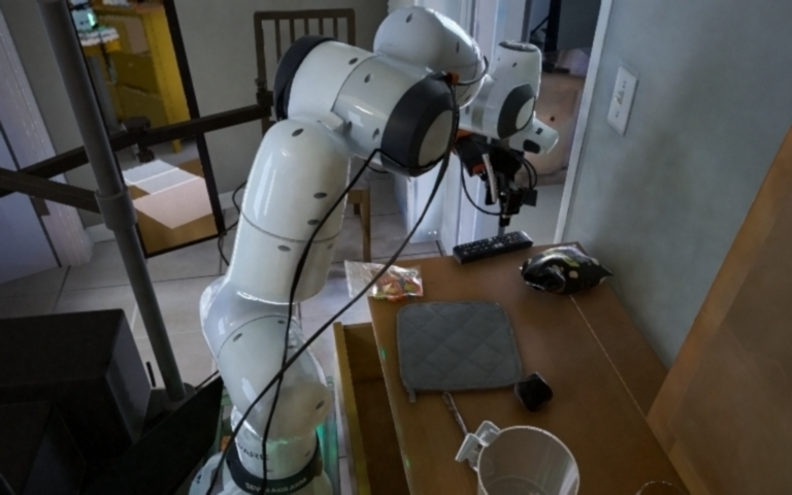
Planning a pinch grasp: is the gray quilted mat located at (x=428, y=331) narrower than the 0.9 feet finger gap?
Yes.
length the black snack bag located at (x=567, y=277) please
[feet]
0.5 feet.
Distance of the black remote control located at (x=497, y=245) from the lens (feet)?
4.3 feet.
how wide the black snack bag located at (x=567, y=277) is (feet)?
0.3 feet.
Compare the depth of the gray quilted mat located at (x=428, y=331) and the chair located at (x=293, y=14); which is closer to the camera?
The gray quilted mat.
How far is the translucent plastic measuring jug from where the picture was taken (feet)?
2.9 feet.
